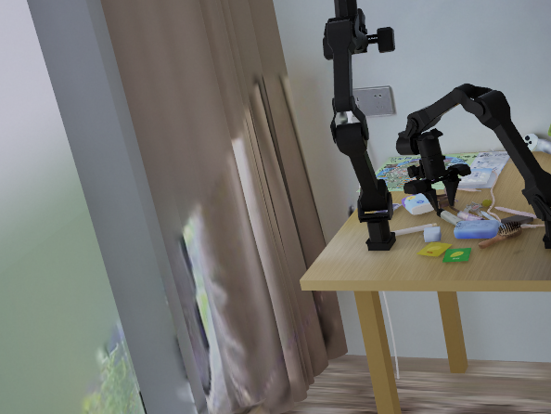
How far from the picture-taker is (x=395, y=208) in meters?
2.912

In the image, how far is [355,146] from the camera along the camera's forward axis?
2.481 m

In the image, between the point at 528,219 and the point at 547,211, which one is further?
the point at 528,219

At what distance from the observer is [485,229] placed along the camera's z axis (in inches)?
102.90

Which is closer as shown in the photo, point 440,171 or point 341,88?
point 341,88

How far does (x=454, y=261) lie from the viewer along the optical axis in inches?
99.68

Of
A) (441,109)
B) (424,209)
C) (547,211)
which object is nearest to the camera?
(547,211)

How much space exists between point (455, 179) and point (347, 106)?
49.5 centimetres

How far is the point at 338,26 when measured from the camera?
8.104 ft

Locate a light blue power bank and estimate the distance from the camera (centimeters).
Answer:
[468,230], 263.1 centimeters

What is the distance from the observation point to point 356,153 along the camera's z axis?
2512 millimetres

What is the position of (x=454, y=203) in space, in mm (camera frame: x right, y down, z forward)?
(498, -9, 2845)

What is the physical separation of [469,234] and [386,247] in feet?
0.713

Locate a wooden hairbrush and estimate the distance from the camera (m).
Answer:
(518, 231), 2.596 m

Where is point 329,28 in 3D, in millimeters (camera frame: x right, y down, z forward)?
(132, -434, 2476)

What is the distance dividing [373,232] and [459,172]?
0.991ft

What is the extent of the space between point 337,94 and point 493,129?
403 mm

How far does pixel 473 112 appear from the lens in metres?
2.511

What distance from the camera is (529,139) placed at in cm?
312.2
